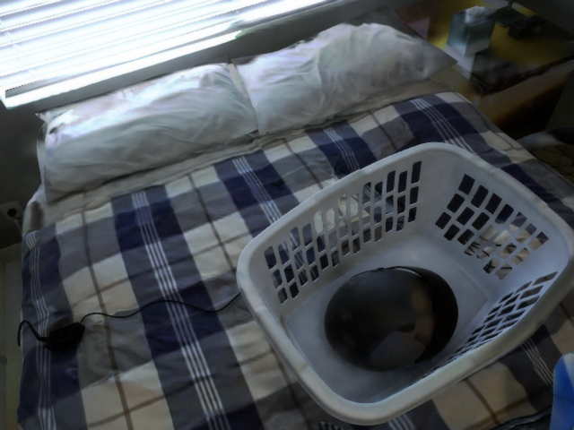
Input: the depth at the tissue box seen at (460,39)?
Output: About 1.6 metres from the camera.
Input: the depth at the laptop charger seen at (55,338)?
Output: About 1.0 metres from the camera.
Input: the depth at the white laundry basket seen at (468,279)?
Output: About 1.0 metres from the camera.
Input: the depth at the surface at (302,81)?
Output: About 1.4 metres from the camera.
